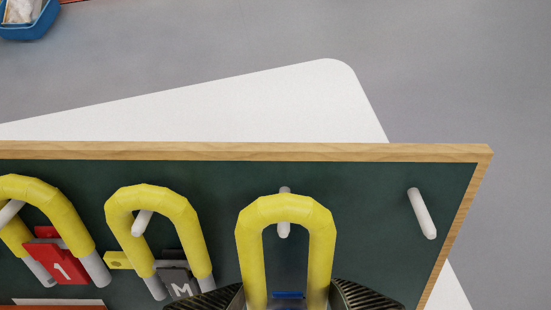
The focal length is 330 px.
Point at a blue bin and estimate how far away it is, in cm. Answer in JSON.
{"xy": [32, 32], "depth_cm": 160.2}
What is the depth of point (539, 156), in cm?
130.2
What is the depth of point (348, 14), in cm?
174.6
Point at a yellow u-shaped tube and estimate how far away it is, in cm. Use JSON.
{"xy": [319, 246], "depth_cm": 14.7}
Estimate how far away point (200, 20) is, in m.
1.722
